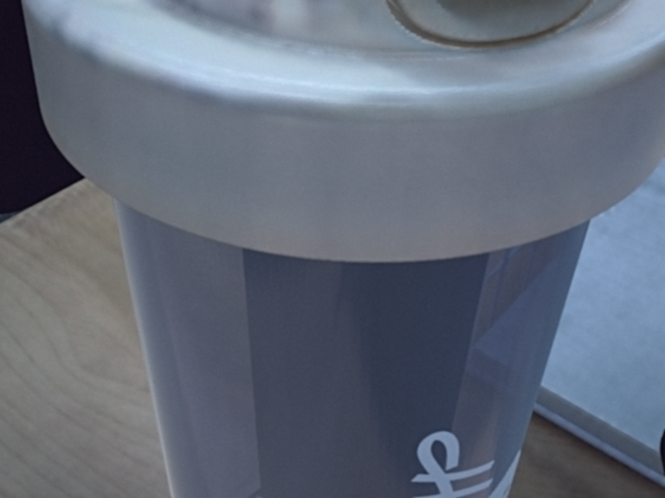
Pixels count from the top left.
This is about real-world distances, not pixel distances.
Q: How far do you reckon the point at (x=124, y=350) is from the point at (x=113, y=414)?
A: 27 mm.
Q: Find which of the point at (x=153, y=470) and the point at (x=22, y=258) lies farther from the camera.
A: The point at (x=22, y=258).
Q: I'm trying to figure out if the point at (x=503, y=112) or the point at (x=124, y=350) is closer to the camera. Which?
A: The point at (x=503, y=112).
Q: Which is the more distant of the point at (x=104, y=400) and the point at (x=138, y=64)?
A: The point at (x=104, y=400).
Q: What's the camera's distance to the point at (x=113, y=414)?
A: 248 mm.
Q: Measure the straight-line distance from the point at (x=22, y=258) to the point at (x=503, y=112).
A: 271 mm.
